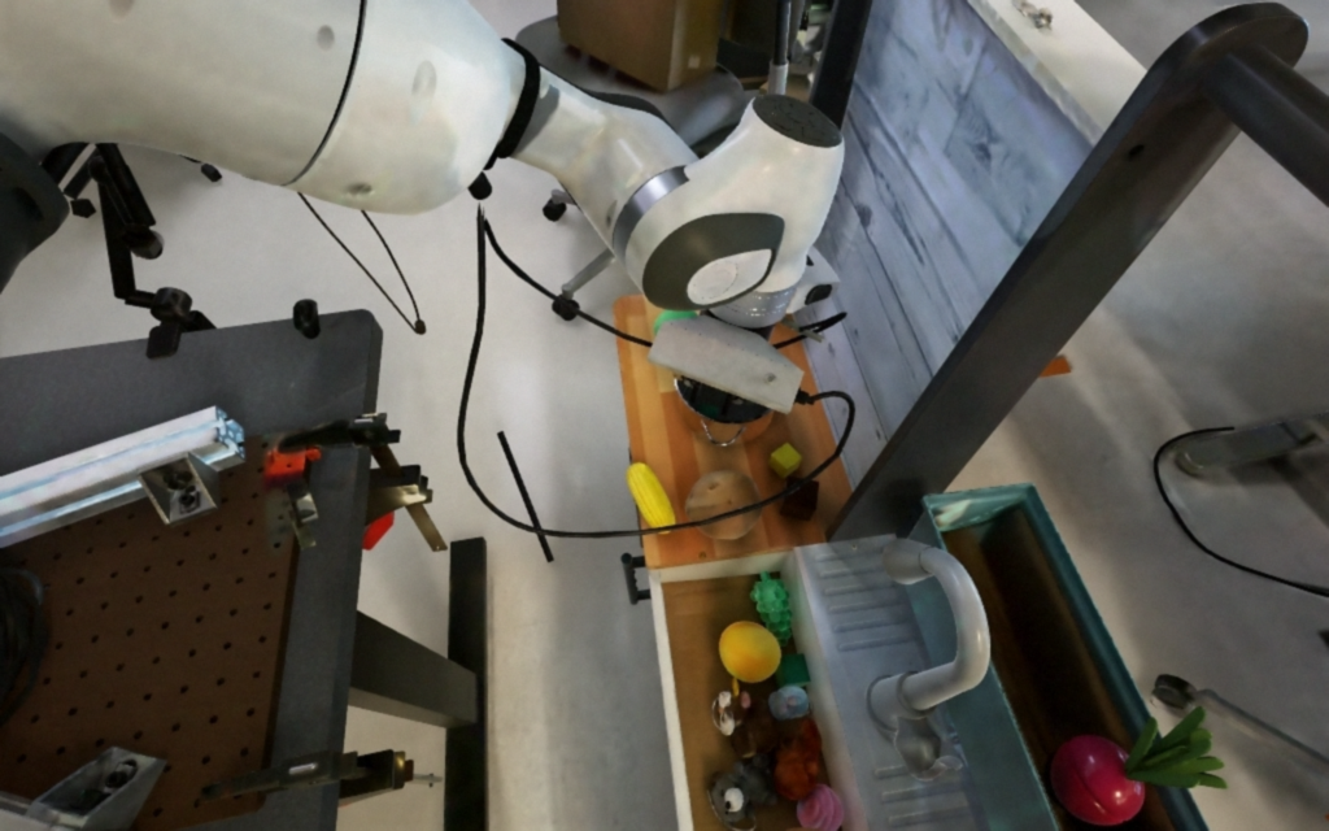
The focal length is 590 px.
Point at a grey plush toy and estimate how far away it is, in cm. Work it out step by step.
Pixel: (743, 790)
Edges: (715, 805), (774, 785)
Size in pixels = sqrt((774 - 715)^2 + (805 - 785)^2) = 62 px
Physical size ≈ 6.2 cm
Depth = focal length * physical size / size in pixels = 590 * 6.2 / 62 = 59.0 cm
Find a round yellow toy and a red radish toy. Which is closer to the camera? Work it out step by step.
Round yellow toy: at (754, 657), depth ≈ 62.8 cm
Red radish toy: at (1097, 795), depth ≈ 39.2 cm
Comparison: 39.2 < 62.8
Answer: red radish toy
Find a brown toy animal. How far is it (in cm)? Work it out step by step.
Pixel: (759, 727)
Edges: (724, 734), (768, 702)
Size in pixels = sqrt((768 - 724)^2 + (734 - 702)^2) = 54 px
Physical size ≈ 5.8 cm
Depth = focal length * physical size / size in pixels = 590 * 5.8 / 54 = 63.4 cm
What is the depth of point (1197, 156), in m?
0.273
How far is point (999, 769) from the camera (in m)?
0.445
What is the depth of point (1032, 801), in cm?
40.7
